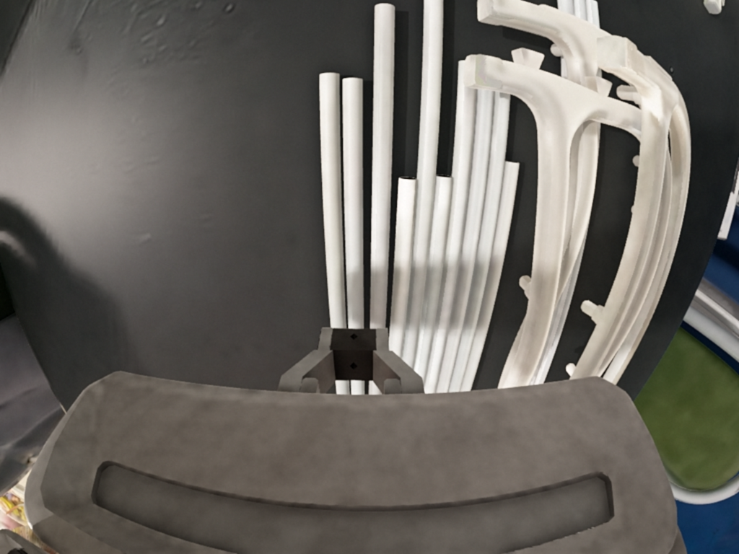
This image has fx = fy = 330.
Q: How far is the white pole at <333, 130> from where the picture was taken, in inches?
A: 5.8 in
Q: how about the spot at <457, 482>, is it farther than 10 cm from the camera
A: nope
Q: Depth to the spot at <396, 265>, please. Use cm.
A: 18.5 cm
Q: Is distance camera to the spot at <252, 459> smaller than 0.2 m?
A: yep
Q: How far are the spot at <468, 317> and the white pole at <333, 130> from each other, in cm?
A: 14.0 cm
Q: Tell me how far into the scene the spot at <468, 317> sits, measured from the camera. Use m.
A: 0.206 m
